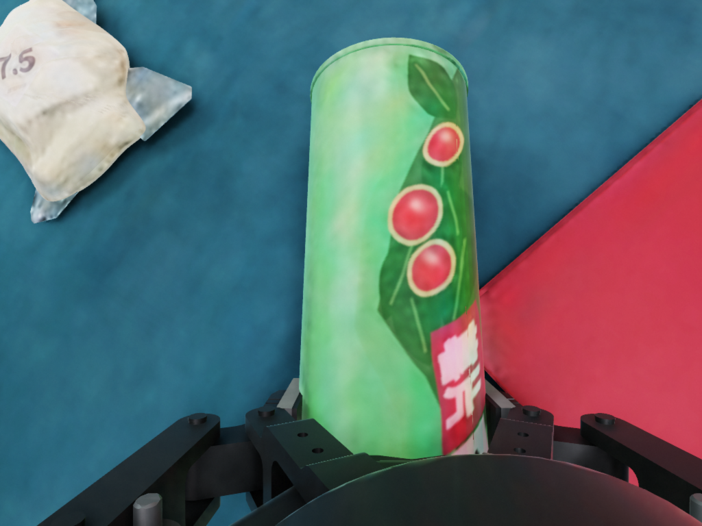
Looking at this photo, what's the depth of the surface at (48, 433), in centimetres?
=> 21.2 centimetres
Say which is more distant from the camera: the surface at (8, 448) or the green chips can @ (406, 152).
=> The surface at (8, 448)
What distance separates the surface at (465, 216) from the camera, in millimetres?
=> 152 millimetres
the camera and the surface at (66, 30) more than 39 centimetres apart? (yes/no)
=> No
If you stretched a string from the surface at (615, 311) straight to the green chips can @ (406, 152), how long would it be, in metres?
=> 0.111 metres
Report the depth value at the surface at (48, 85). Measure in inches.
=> 8.7 inches
